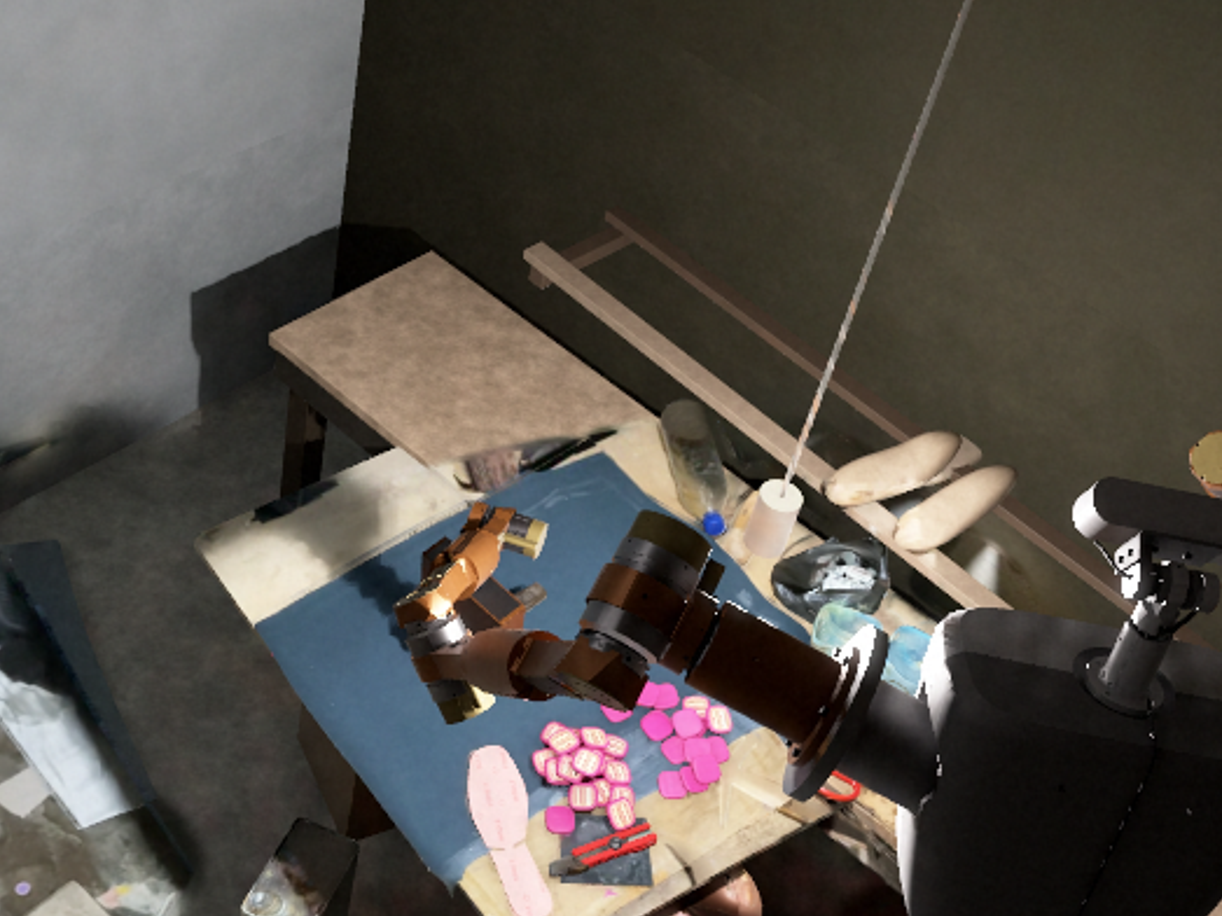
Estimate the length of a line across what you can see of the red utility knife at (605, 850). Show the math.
Real size ~ 15.3 cm
Opposite edges: (549, 872), (654, 832)
Size in the image = sqrt((654 - 549)**2 + (872 - 832)**2) = 112 px
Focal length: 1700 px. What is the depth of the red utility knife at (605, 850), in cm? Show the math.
Depth = focal length * real size / size in the image = 1700 * 15.3 / 112 = 232.2 cm
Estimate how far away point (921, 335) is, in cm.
252.7
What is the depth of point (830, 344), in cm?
265.4
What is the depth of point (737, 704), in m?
1.473
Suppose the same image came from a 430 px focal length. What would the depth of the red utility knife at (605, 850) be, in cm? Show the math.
Depth = focal length * real size / size in the image = 430 * 15.3 / 112 = 58.7 cm
